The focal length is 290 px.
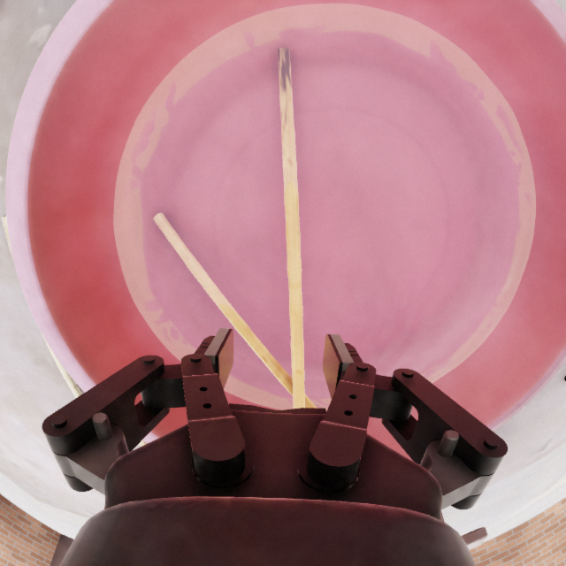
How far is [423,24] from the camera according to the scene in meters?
0.14

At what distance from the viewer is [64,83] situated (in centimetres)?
10.1

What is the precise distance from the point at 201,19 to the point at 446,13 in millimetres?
163

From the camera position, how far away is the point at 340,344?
0.14 m

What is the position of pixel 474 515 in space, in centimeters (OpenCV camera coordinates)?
(95.2, 115.4, 89.8)

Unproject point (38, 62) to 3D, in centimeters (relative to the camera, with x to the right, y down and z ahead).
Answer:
(-13.5, -12.2, 8.6)

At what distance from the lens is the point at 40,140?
113 mm

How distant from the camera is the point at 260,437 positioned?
71 mm

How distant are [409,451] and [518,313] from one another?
0.25 metres

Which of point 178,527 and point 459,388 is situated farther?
point 459,388

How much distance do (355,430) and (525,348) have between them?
0.28 metres

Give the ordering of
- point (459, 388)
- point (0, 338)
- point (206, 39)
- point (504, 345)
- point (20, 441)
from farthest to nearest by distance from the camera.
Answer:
point (20, 441) > point (0, 338) > point (459, 388) > point (504, 345) > point (206, 39)

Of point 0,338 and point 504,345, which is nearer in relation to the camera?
point 504,345

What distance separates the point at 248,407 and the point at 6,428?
1079 millimetres

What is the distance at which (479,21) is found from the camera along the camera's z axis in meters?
0.10

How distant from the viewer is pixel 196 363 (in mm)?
108

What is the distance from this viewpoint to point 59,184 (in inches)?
5.72
